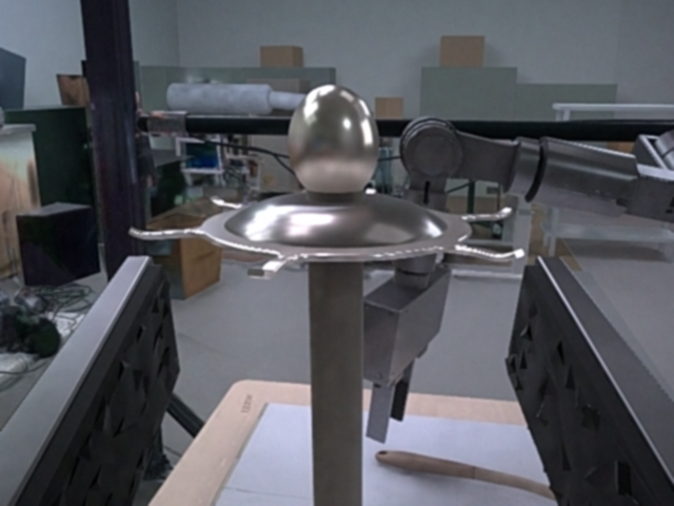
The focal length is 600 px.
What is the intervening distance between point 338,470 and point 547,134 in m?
1.196

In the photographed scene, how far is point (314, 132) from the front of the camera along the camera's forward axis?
18.2cm

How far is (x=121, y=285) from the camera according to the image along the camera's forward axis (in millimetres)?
90

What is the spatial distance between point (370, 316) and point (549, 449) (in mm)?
510

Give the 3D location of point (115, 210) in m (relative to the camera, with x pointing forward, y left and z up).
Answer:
(1.440, 0.529, 0.102)

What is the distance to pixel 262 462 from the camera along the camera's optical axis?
72.8cm

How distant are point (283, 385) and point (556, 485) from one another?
90.4cm

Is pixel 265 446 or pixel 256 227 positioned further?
pixel 265 446

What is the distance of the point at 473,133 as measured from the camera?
130.6 cm

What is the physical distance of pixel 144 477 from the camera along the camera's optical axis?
64.93 inches

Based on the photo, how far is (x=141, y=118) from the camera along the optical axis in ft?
4.721

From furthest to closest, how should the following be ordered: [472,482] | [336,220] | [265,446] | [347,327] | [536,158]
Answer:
1. [265,446]
2. [472,482]
3. [536,158]
4. [347,327]
5. [336,220]

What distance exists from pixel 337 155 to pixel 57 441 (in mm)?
132

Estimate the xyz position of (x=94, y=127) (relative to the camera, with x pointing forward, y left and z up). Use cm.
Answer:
(139.1, 56.0, 29.0)

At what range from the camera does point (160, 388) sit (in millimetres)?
94

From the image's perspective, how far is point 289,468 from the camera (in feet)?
2.348

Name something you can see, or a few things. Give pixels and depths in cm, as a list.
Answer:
- steel utensil stand [332, 225]: 17.4 cm

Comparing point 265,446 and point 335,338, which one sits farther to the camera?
point 265,446
